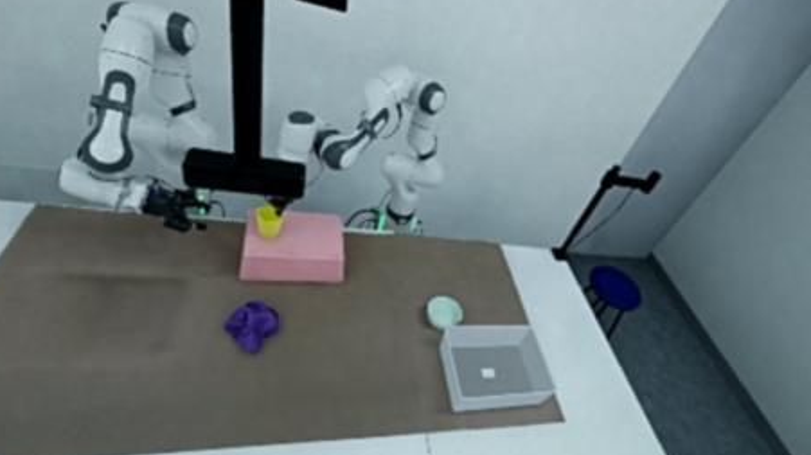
Edge to edge, the clear box at (479, 371) spans about 34 cm.
The estimated depth of the clear box at (479, 371) from the camera is 140 cm.
